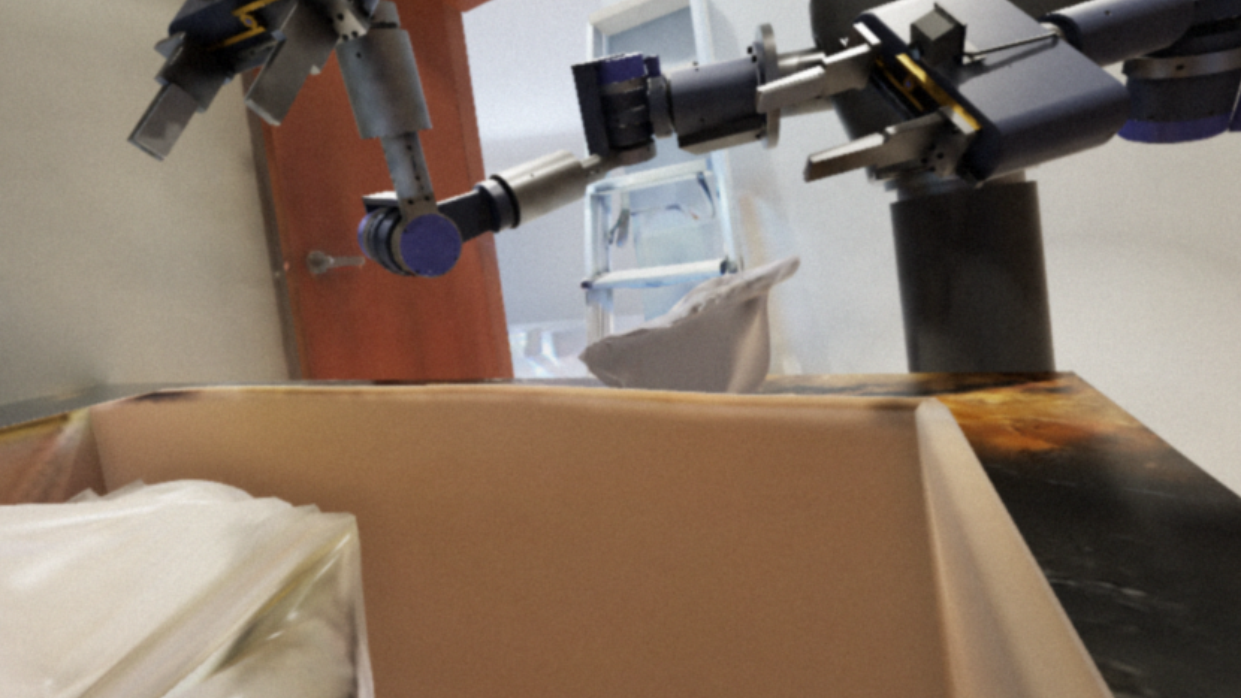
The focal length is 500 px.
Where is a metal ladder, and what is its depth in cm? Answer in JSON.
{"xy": [595, 307], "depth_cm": 125.7}
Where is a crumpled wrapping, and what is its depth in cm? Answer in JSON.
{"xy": [663, 354], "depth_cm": 25.9}
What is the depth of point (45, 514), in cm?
10.1
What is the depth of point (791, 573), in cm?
6.8
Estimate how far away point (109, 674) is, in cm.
8.8
